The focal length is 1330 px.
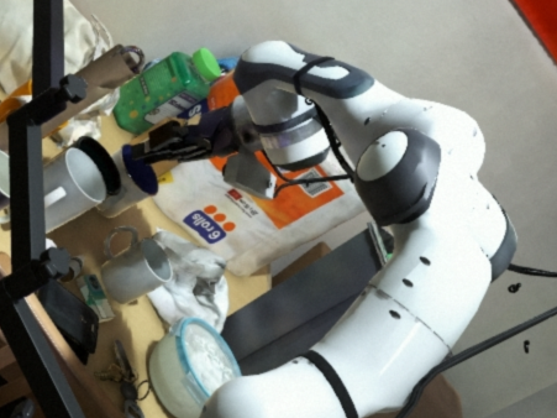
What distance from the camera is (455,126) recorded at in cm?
152.2

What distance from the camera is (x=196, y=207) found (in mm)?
2348

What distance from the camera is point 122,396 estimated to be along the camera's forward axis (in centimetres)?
192.4

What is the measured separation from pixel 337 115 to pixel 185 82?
0.720 meters

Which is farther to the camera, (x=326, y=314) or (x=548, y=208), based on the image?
(x=548, y=208)

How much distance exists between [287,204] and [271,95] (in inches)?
24.39

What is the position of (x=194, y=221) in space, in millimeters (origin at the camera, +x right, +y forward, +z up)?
(-150, 2374, -23)

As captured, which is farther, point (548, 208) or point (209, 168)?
point (548, 208)

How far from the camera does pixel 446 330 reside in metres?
1.370

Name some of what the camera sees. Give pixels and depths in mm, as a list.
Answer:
- small packet (92, 293): 1963 mm
- small white mug (143, 270): 2010 mm
- food container (166, 385): 1979 mm

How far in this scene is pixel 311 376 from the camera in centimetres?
134.4

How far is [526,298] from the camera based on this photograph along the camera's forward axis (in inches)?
114.93

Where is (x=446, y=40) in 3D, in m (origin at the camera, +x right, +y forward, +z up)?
(0.322, 2.537, 0.323)

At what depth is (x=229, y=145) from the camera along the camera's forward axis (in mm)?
1929

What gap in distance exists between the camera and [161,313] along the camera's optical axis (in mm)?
2131

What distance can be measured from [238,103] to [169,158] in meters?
0.162

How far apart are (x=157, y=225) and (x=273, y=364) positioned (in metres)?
0.336

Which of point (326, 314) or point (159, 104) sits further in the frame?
point (159, 104)
